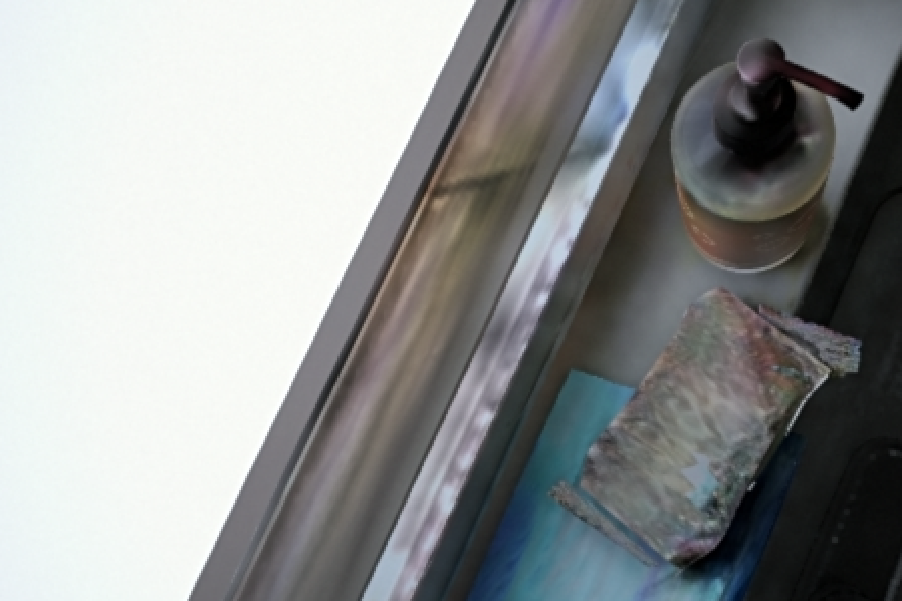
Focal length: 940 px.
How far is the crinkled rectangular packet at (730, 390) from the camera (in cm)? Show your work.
Physical span ~ 12.1 cm
Edges: (624, 522), (791, 316)
Span in the image = sqrt((791 - 624)**2 + (522 - 316)**2) = 265 px
Depth = focal length * physical span / span in the image = 940 * 12.1 / 265 = 42.9 cm
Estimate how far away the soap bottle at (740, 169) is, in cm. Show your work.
Physical span ~ 6.2 cm
Edges: (671, 147), (821, 195)
Span in the image = sqrt((821 - 671)**2 + (195 - 147)**2) = 157 px
Depth = focal length * physical span / span in the image = 940 * 6.2 / 157 = 37.1 cm
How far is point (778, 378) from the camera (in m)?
0.427
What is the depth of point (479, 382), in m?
0.415
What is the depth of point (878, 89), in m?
0.467
